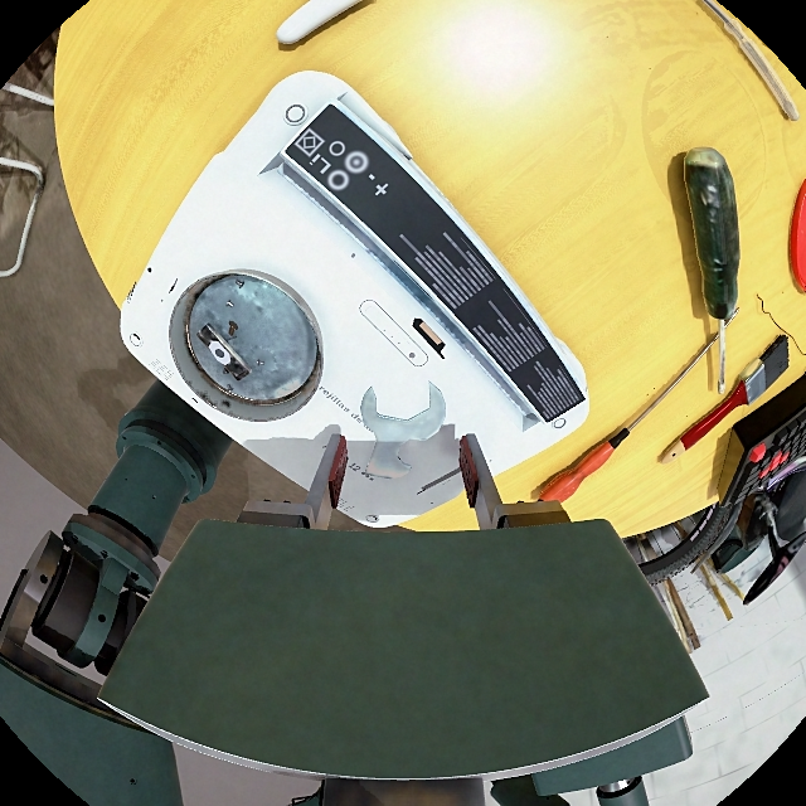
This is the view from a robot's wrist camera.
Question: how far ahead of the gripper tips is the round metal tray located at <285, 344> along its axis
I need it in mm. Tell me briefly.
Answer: I'd say 15 millimetres.

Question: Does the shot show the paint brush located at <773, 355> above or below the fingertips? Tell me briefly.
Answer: In the shot, the paint brush located at <773, 355> is above the fingertips.

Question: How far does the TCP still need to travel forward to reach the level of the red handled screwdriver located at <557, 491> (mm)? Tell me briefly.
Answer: The red handled screwdriver located at <557, 491> is 52 millimetres ahead.

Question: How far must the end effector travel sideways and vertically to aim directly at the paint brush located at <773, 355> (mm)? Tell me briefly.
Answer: Shift 340 millimetres right and 60 millimetres up.

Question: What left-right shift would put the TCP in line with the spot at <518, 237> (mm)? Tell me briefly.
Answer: Best guess: 62 millimetres right.

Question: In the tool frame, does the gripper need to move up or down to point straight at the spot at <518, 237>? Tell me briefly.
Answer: It's up in the gripper's frame.

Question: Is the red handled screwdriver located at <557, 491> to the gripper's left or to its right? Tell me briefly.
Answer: I'd say right.

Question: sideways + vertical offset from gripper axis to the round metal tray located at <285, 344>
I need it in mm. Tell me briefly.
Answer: You'd move 63 millimetres left and 54 millimetres up.

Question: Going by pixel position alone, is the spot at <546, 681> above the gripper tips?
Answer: No.

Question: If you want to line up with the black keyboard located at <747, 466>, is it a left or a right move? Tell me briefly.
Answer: From what I can see, right.

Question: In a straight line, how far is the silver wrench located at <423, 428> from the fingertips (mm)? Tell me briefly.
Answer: Estimated at 29 millimetres.

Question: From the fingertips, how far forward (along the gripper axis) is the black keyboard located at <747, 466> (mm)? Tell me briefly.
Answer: Roughly 29 millimetres ahead of the tips.

